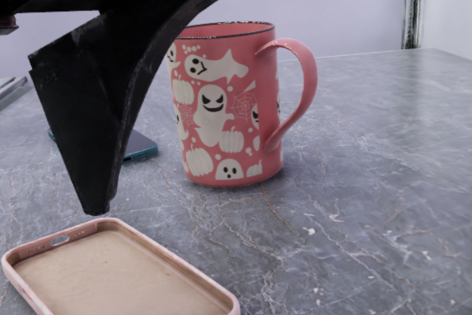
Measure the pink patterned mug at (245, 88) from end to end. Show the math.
Physical span ~ 14.0 cm
Endpoints: (235, 21), (260, 181)
Span in the image = sqrt((260 - 235)**2 + (181 - 21)**2) = 162 px
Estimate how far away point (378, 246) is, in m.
0.311
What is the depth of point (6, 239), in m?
0.349
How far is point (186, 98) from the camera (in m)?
0.377
